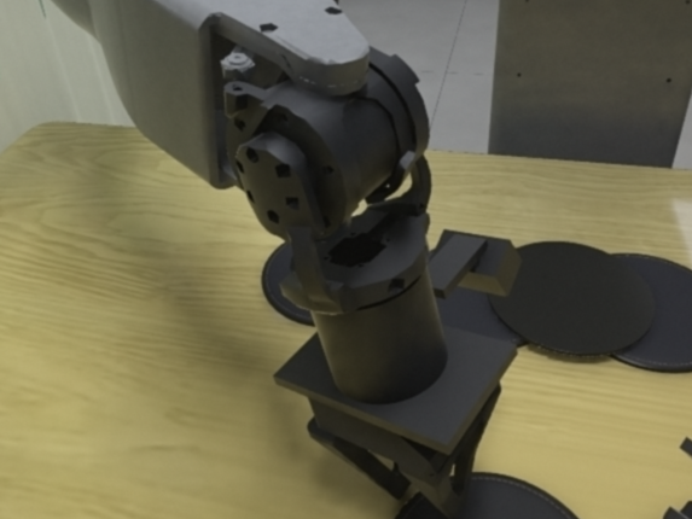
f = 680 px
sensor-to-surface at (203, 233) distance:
58.7 cm
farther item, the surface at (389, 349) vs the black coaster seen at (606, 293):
The black coaster seen at (606, 293)
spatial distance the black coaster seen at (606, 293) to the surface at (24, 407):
40.9 cm
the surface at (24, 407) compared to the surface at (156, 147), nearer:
The surface at (24, 407)
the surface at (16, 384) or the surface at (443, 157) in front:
The surface at (16, 384)
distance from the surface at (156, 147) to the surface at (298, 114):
50.5 cm
